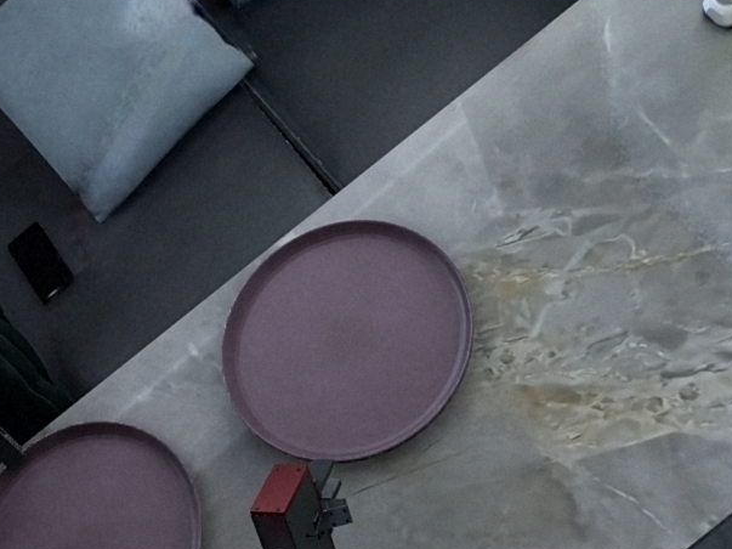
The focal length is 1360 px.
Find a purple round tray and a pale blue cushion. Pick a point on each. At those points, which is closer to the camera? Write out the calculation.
Purple round tray: pixel (379, 304), depth ≈ 183.9 cm
Pale blue cushion: pixel (122, 21), depth ≈ 235.2 cm
Compare the depths: 183.9 < 235.2
Closer to the camera: purple round tray
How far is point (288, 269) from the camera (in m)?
1.904
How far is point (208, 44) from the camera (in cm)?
239.1
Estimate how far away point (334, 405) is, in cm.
180.2
